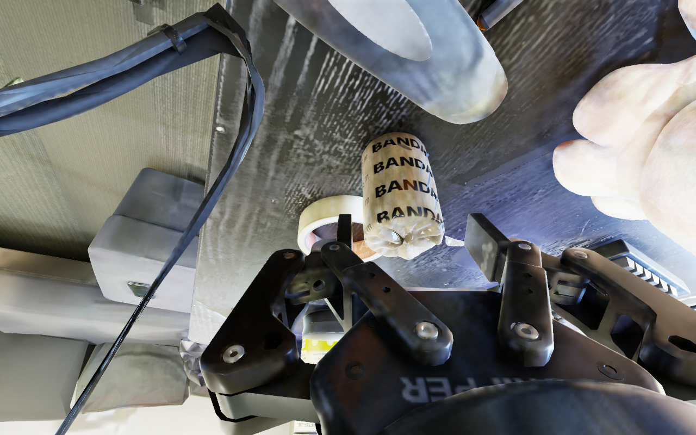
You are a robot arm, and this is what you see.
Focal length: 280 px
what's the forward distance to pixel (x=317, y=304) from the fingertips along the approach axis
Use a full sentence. The axial distance from the jaws to pixel (x=317, y=304) is 0.238 m.
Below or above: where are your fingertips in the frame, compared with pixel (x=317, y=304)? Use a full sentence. The fingertips appear above pixel (x=317, y=304) in the frame.
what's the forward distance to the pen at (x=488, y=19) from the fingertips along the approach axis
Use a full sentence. The axial distance from the jaws to the pen at (x=488, y=19) is 0.013 m.
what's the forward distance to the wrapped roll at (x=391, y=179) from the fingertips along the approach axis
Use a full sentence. The axial distance from the jaws to the wrapped roll at (x=391, y=179) is 0.014 m.
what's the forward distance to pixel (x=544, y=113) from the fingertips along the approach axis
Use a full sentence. The axial distance from the jaws to pixel (x=544, y=113) is 0.051 m.
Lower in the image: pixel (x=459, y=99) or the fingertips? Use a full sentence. The fingertips are lower in the image.
